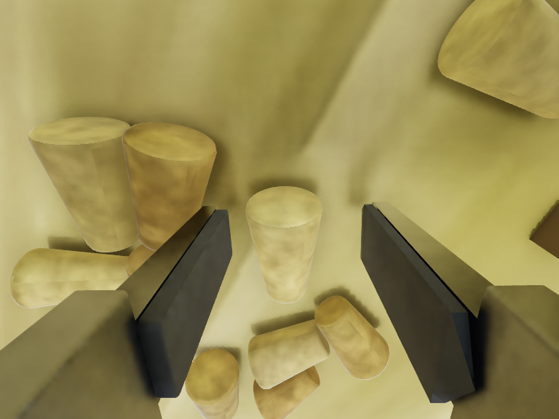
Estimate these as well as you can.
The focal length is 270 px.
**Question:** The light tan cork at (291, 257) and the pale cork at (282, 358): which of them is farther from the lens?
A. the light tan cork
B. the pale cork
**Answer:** B

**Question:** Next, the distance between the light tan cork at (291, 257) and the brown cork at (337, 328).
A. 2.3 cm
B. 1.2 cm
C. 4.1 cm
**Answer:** C

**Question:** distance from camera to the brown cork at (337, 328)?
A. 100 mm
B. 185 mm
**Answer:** A

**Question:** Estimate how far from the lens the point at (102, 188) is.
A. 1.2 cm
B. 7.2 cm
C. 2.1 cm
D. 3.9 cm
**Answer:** B

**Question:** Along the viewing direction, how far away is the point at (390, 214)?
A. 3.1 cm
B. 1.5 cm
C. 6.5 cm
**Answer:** C

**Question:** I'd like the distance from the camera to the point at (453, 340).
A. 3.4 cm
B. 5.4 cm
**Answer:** A

